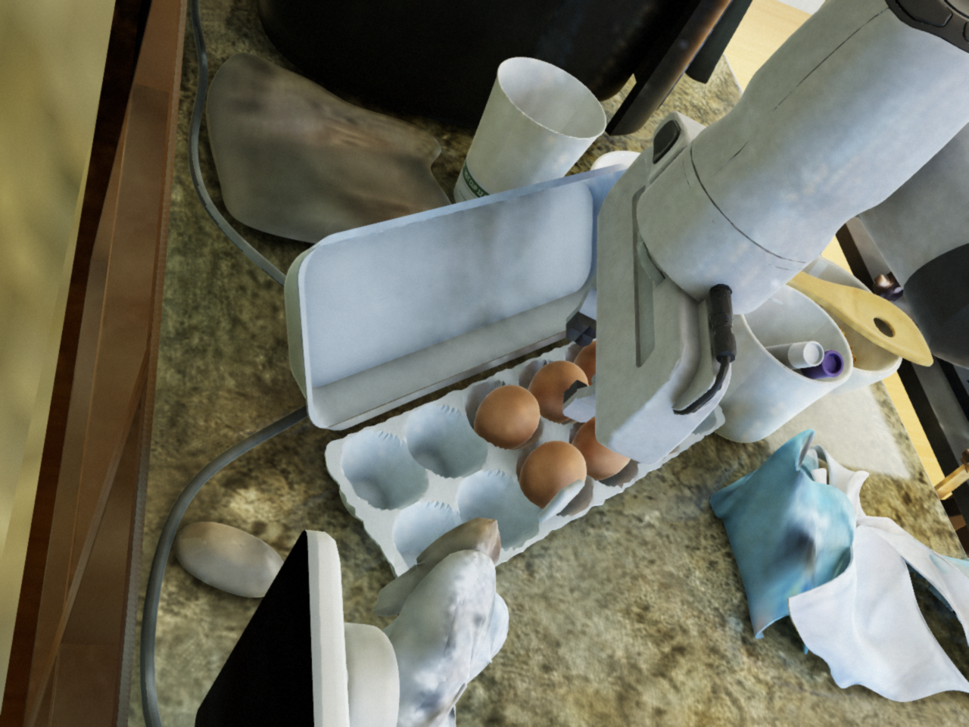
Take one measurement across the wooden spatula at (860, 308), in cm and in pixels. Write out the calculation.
True span ≈ 11.9 cm
Opposite edges: (810, 274), (931, 355)
Apparent span = √((931 - 810)² + (355 - 274)²) = 146 px
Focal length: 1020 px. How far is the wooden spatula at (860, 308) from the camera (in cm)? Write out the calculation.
Depth = focal length · true span / apparent span = 1020 · 11.9 / 146 = 83.1 cm
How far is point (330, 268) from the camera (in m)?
0.563
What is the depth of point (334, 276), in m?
0.566
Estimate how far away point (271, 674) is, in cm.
24.1
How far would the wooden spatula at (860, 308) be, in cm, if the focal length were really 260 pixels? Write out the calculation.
Depth = focal length · true span / apparent span = 260 · 11.9 / 146 = 21.2 cm
